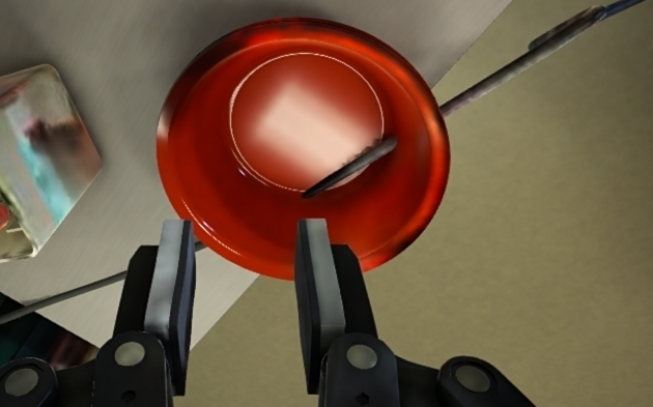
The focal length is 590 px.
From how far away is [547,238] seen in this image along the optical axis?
1.52m

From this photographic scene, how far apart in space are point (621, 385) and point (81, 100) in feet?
5.92

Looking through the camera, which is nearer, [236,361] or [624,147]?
[624,147]

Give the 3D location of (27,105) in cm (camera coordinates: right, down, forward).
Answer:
(-17.4, -5.7, 32.1)

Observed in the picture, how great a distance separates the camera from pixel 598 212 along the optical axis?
4.841 ft

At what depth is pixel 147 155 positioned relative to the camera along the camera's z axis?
389mm

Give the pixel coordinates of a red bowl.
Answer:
(253,107)

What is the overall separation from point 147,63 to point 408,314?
1.44 meters

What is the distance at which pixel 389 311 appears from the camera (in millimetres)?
1691

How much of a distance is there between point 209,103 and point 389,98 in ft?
0.34

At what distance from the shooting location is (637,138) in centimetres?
136.7

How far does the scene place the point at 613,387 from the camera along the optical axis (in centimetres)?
178.6

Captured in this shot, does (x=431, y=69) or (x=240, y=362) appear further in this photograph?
(x=240, y=362)

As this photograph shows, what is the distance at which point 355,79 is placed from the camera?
13.34 inches

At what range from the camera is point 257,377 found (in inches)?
74.27

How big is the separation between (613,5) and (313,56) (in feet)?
0.60

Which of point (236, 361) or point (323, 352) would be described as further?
point (236, 361)

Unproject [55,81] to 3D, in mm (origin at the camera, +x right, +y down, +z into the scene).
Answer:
(-172, -78, 351)
